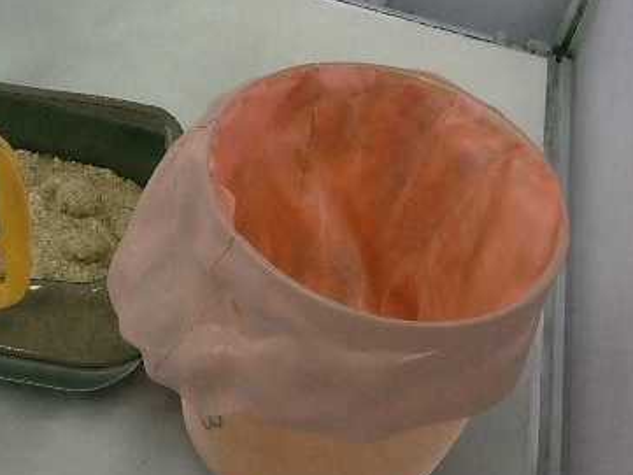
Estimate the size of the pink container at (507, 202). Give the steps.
Actual span ≈ 26.6 cm
Opposite edges: (149, 178), (538, 327)
Apparent span = √((538 − 149)² + (327 − 178)²) = 417 px
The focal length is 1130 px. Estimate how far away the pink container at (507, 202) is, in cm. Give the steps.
Distance from the camera = focal length × actual span ÷ apparent span = 1130 × 26.6 ÷ 417 = 72.1 cm
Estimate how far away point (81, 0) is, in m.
1.23
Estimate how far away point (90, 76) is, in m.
1.14
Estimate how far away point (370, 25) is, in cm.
129.1
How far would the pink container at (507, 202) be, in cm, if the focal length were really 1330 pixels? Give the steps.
Distance from the camera = focal length × actual span ÷ apparent span = 1330 × 26.6 ÷ 417 = 84.8 cm
